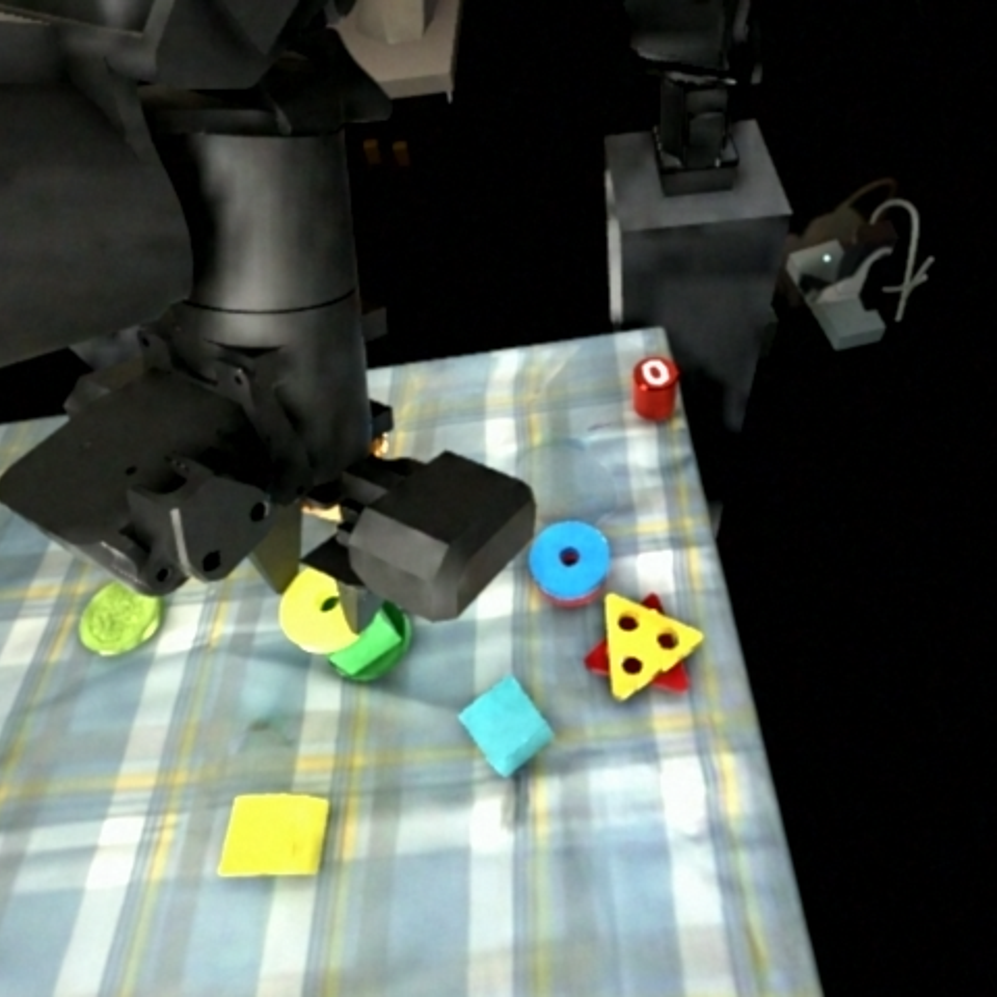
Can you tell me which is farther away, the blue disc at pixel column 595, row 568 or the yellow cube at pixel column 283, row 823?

That would be the blue disc.

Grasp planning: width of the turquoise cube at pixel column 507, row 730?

30 mm or so.

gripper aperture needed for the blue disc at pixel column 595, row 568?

That'd be about 44 mm.

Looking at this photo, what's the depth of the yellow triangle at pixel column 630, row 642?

318 mm or so.

